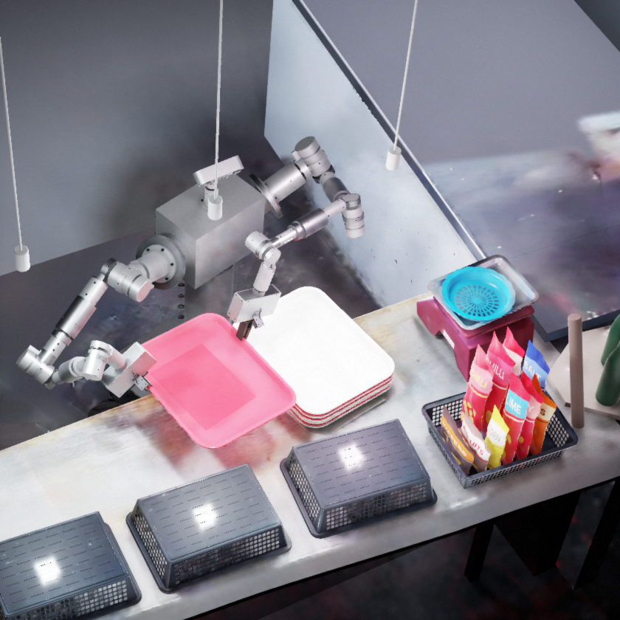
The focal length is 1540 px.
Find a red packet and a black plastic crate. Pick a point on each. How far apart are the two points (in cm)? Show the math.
Red packet: at (477, 384), depth ≈ 443.6 cm
Black plastic crate: at (218, 500), depth ≈ 425.6 cm
Difference in the image plane ≈ 79.4 cm
Depth difference = 443.6 - 425.6 = 18.0 cm
Distance = sqrt(difference in the image plane^2 + depth difference^2) = sqrt(79.4^2 + 18.0^2) = 81.4 cm
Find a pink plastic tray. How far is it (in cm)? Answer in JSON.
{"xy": [198, 394], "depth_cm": 446.5}
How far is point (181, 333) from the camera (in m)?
4.606
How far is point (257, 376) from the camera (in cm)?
453.4
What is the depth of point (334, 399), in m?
4.580
